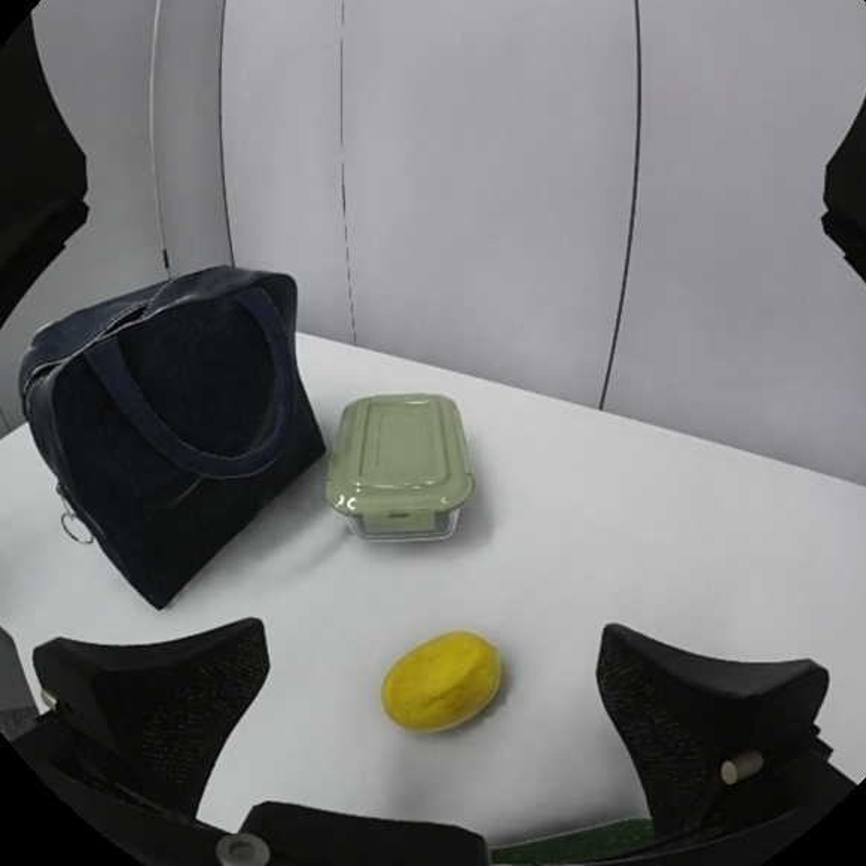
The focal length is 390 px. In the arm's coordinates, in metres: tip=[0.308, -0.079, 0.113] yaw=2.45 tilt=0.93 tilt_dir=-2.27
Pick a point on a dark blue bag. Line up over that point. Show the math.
Dark blue bag: pixel (103, 402)
Going straight down, the gripper lands at: (435, 715)
Offset right in the picture: about -0.195 m
Offset up in the picture: about 0.093 m
Picture right, in the arm's axes = (cos(yaw), sin(yaw)) = (cos(2.45), sin(2.45)) = (-0.770, 0.638)
Picture up, in the arm's axes = (-sin(yaw), cos(yaw)) = (-0.638, -0.770)
Move = offset right * picture right + offset up * picture up = -0.195 * (-0.770, 0.638) + 0.093 * (-0.638, -0.770) = (0.091, -0.196) m
Goal = tip + move = (0.308, -0.079) + (0.091, -0.196) = (0.399, -0.275) m
Length of the move = sqrt(0.091^2 + (-0.196)^2) = 0.216 m
Lined up before the move (within 0.02 m)? 0.216 >= 0.02, so no
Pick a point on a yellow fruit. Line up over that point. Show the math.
Yellow fruit: pixel (441, 665)
Going straight down, the gripper lands at: (435, 715)
Offset right in the picture: about 0.002 m
Offset up in the picture: about 0.025 m
Picture right, in the arm's axes = (cos(yaw), sin(yaw)) = (cos(2.45), sin(2.45)) = (-0.770, 0.638)
Picture up, in the arm's axes = (-sin(yaw), cos(yaw)) = (-0.638, -0.770)
Move = offset right * picture right + offset up * picture up = 0.002 * (-0.770, 0.638) + 0.025 * (-0.638, -0.770) = (-0.017, -0.018) m
Goal = tip + move = (0.308, -0.079) + (-0.017, -0.018) = (0.291, -0.097) m
Length of the move = sqrt((-0.017)^2 + (-0.018)^2) = 0.025 m
Lined up before the move (within 0.02 m)? 0.025 >= 0.02, so no
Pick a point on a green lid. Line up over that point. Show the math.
Green lid: pixel (423, 451)
Going straight down, the gripper lands at: (435, 715)
Offset right in the picture: about -0.014 m
Offset up in the picture: about 0.178 m
Picture right, in the arm's axes = (cos(yaw), sin(yaw)) = (cos(2.45), sin(2.45)) = (-0.770, 0.638)
Picture up, in the arm's axes = (-sin(yaw), cos(yaw)) = (-0.638, -0.770)
Move = offset right * picture right + offset up * picture up = -0.014 * (-0.770, 0.638) + 0.178 * (-0.638, -0.770) = (-0.103, -0.146) m
Goal = tip + move = (0.308, -0.079) + (-0.103, -0.146) = (0.205, -0.225) m
Length of the move = sqrt((-0.103)^2 + (-0.146)^2) = 0.179 m
Lined up before the move (within 0.02 m)? 0.179 >= 0.02, so no
